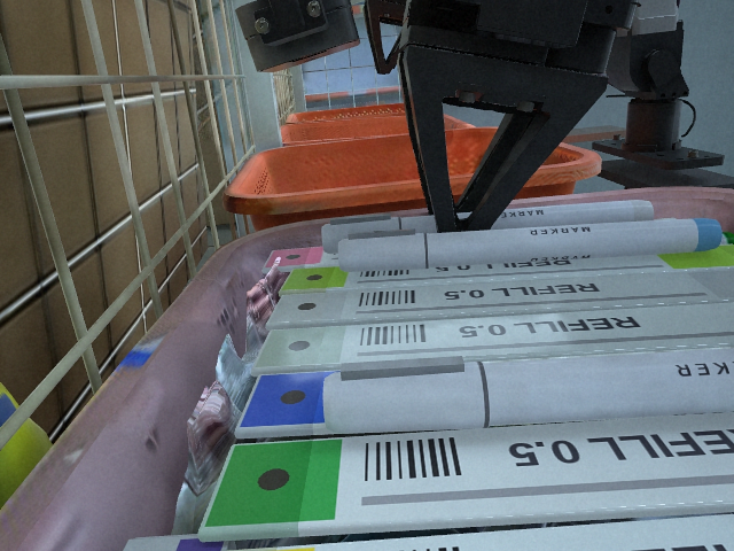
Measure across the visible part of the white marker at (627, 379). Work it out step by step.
Physical size ≈ 1.3 cm
Edges: (626, 354), (629, 417)
Size in the image = √((629 - 626)² + (417 - 354)²) = 63 px
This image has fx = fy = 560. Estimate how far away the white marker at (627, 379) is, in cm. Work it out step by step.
Distance from the camera = focal length × physical size / size in the image = 560 × 1.3 / 63 = 11.6 cm
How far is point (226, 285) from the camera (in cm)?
21.7
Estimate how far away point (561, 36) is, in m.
0.17
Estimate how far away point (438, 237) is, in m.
0.21
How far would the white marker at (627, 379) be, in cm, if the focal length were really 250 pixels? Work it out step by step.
Distance from the camera = focal length × physical size / size in the image = 250 × 1.3 / 63 = 5.2 cm
